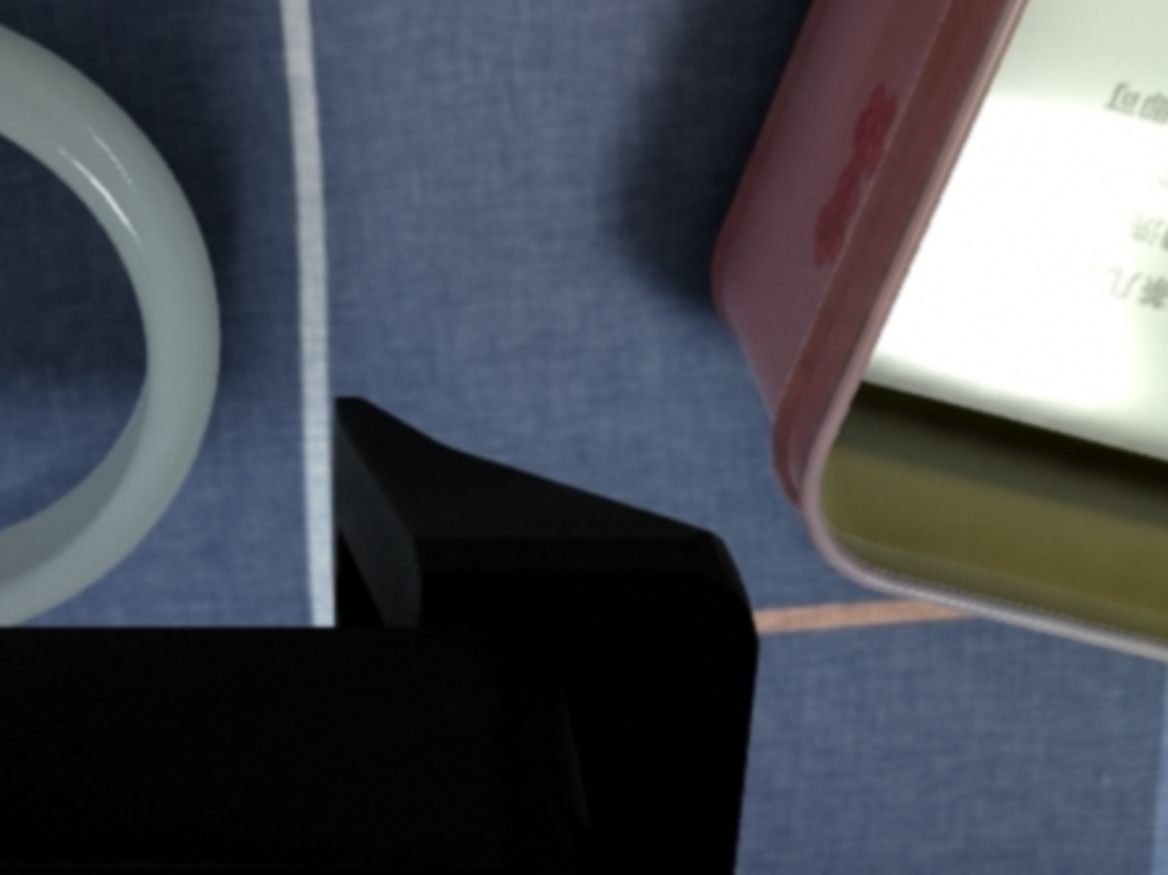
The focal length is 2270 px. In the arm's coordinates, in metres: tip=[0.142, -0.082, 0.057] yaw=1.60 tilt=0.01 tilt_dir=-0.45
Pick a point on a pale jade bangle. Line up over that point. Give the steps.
Pale jade bangle: at (35, 108)
Spot straight below the gripper: (154, 355)
Error right in the image ≈ -0.011 m
Error up in the image ≈ 0.027 m
Image right, in the arm's axes = (cos(yaw), sin(yaw)) = (cos(1.60), sin(1.60)) = (-0.029, 1.000)
Image up, in the arm's axes = (-sin(yaw), cos(yaw)) = (-1.000, -0.029)
Move = error right × image right + error up × image up = -0.011 × (-0.029, 1.000) + 0.027 × (-1.000, -0.029) = (-0.027, -0.012) m
Goal = tip + move = (0.142, -0.082) + (-0.027, -0.012) = (0.115, -0.094) m
Length of the move = √((-0.027)² + (-0.012)²) = 0.030 m
Lined up already (within 0.02 m)? 0.030 ≥ 0.02, so no
